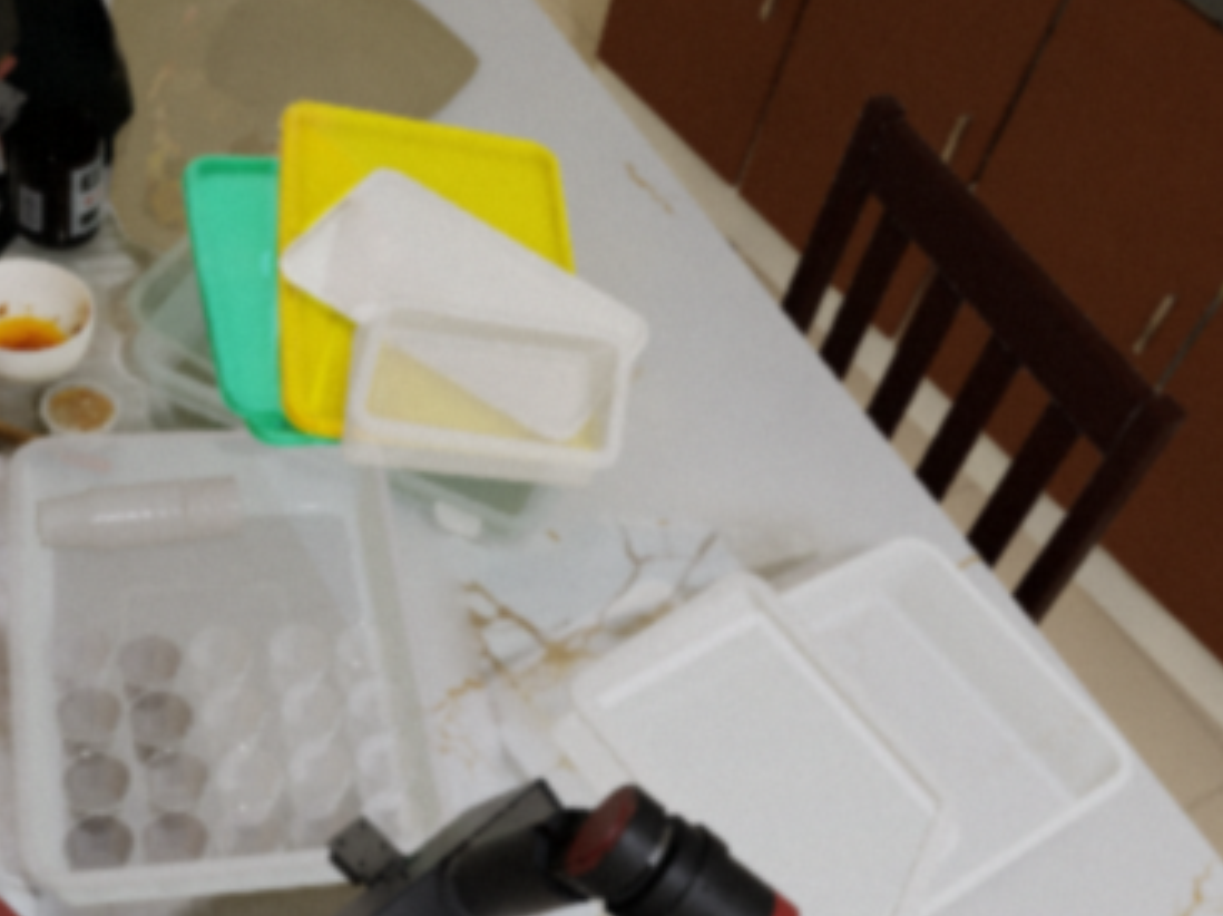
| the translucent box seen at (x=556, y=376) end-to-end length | 0.2 meters |
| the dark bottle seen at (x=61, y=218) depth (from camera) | 1.3 meters |
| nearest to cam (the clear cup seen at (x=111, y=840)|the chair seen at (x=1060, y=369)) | The clear cup |
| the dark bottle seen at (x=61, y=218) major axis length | 0.1 meters |
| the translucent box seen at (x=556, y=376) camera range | 1.3 meters |
